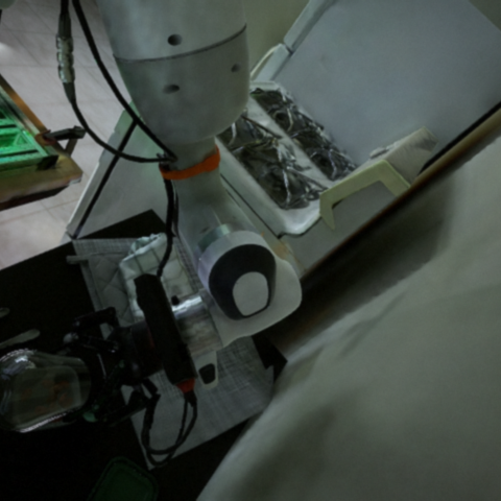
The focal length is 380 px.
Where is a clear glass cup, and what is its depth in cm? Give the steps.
Position in the image: (63, 381)
Endpoints: (17, 350), (49, 421)
Size in pixels = sqrt((49 - 17)^2 + (421 - 350)^2) = 78 px
Actual size ≈ 9.0 cm
Distance = focal length * actual size / size in pixels = 380 * 9.0 / 78 = 43.8 cm
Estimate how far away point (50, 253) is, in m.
0.73
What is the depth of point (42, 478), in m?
0.52
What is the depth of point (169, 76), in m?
0.28
